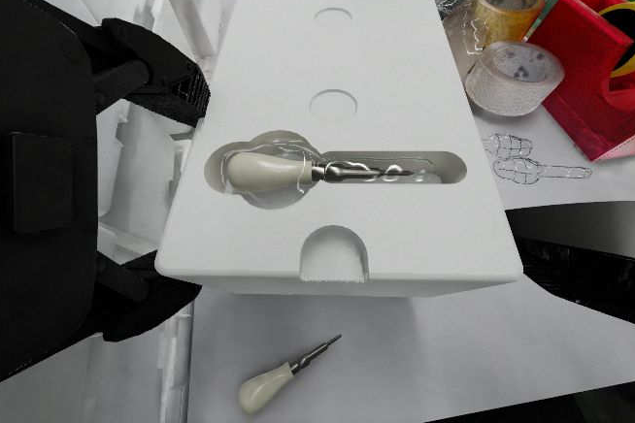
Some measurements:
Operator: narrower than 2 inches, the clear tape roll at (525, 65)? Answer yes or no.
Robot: No
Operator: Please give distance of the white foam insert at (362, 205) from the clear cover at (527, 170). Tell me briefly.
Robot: Just about 12.2 inches.
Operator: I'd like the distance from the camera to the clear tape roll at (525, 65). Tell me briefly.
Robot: 14.2 inches.
